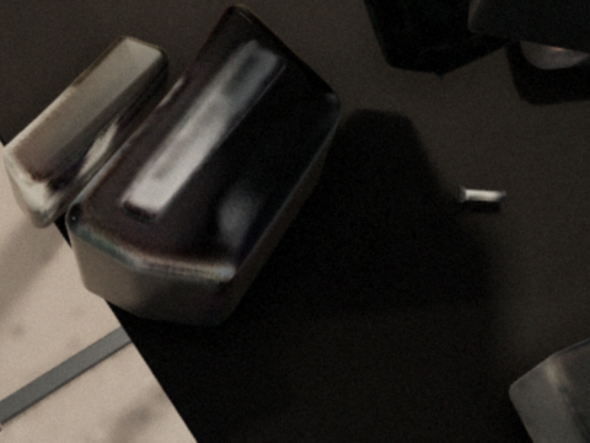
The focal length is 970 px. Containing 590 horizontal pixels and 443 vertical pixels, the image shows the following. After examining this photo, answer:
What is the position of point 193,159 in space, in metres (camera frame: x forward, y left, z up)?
(0.172, 0.018, 0.011)

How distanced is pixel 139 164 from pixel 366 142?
0.209ft

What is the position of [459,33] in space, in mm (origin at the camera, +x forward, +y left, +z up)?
(190, -32, 37)

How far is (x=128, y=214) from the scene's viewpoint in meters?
0.168

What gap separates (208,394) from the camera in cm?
19.1

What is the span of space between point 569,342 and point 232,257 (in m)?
0.079

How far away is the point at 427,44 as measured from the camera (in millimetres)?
193

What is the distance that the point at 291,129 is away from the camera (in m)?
0.178

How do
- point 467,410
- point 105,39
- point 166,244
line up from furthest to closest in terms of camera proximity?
point 105,39, point 467,410, point 166,244

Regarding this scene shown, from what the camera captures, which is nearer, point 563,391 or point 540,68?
point 563,391

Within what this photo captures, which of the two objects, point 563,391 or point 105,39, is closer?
point 563,391

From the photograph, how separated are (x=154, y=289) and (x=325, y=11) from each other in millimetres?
89

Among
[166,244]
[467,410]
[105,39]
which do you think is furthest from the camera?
[105,39]

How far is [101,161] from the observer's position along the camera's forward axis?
198 mm

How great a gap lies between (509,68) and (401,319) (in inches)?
2.72

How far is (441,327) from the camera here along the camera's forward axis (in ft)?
0.663

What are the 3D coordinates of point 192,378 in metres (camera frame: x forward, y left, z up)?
(0.191, 0.020, -0.031)

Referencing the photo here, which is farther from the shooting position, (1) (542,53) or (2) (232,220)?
(1) (542,53)

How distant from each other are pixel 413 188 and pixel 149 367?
7.0 centimetres

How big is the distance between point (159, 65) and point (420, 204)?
0.065 m

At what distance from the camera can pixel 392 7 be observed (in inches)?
7.50

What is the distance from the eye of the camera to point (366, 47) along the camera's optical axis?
22.8cm

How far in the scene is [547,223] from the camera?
0.215 metres
